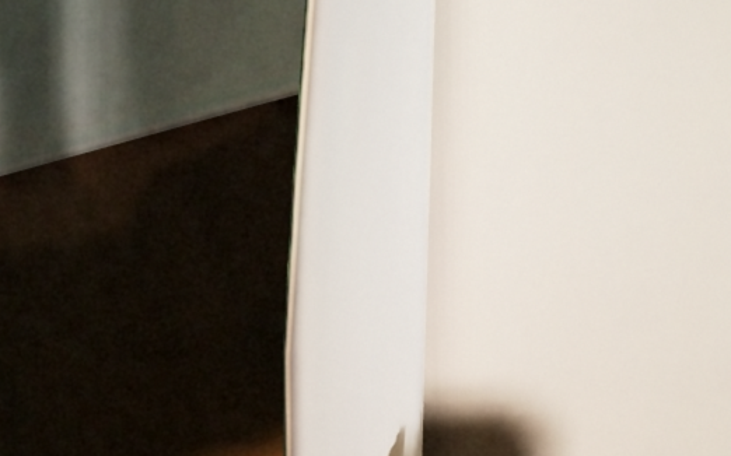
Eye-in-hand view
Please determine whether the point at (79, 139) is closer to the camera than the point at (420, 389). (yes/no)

No.

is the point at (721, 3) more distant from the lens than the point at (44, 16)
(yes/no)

No.

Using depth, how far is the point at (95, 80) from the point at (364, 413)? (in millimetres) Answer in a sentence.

I'd say 271 millimetres.

